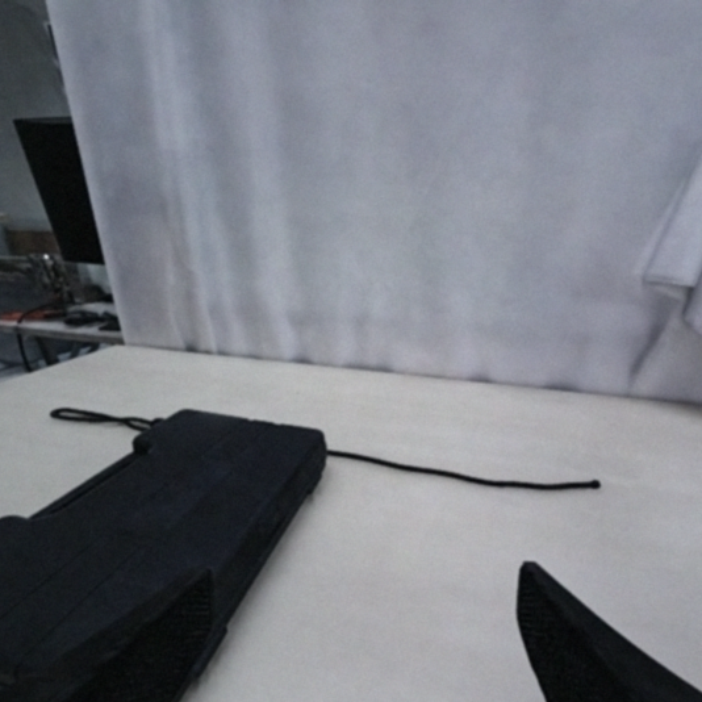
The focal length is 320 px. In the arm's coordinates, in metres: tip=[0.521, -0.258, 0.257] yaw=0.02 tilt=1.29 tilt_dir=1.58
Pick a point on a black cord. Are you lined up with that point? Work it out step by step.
Black cord: at (594, 483)
Where the gripper would land if lowered vertically: below the image
Gap right in the image ≈ 0.272 m
Gap up in the image ≈ 0.248 m
Image right, in the arm's axes = (cos(yaw), sin(yaw)) = (cos(0.02), sin(0.02)) = (1.000, 0.020)
Image up, in the arm's axes = (-sin(yaw), cos(yaw)) = (-0.020, 1.000)
Move = gap right × image right + gap up × image up = 0.272 × (1.000, 0.020) + 0.248 × (-0.020, 1.000) = (0.267, 0.253) m
New position = tip + move = (0.521, -0.258) + (0.267, 0.253) = (0.788, -0.005) m
Length of the move = √(0.267² + 0.253²) = 0.368 m
Lined up (within 0.02 m)? 0.368 ≥ 0.02, so no
